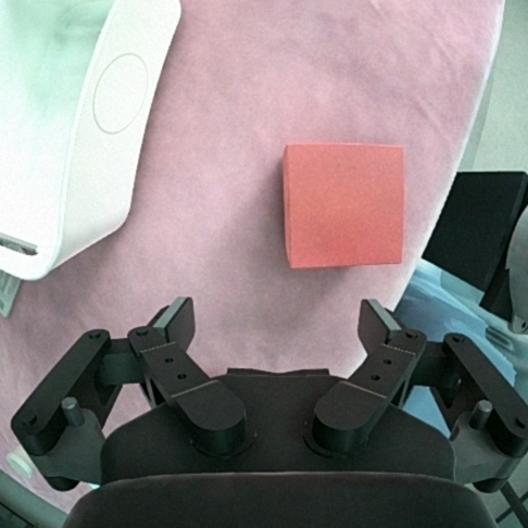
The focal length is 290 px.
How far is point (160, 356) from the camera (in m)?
0.076
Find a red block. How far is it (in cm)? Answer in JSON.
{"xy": [349, 220], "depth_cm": 16.5}
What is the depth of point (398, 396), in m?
0.078
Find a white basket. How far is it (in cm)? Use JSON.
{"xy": [35, 120], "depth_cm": 19.9}
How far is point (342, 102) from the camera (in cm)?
20.9
